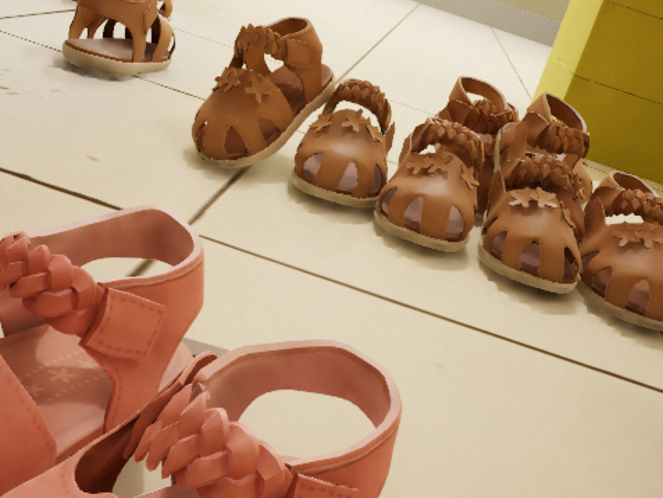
From the camera, how far is the brown sandal seen at (647, 259)?
Options: 50.8 centimetres | 104.1 centimetres | 72.7 centimetres

50.8 centimetres

Measure the straight-line distance from point (262, 92) to the brown sandal seen at (647, 259).
Options: 82.6 centimetres | 142.0 centimetres | 27.9 centimetres | 48.0 centimetres

27.9 centimetres

Give me the range from the camera to point (96, 188).
Options: 75.9 centimetres | 124.3 centimetres | 46.4 centimetres | 203.4 centimetres

46.4 centimetres

farther from camera: point (627, 135) than point (52, 367)?
Options: No | Yes

Yes

What's the distance to point (262, 92) from the camera position?
Options: 26.9 centimetres | 13.1 centimetres | 55.4 centimetres

55.4 centimetres

What's the range from the camera to point (41, 130)?
Options: 52.7 centimetres | 102.7 centimetres | 200.3 centimetres | 390.7 centimetres

52.7 centimetres

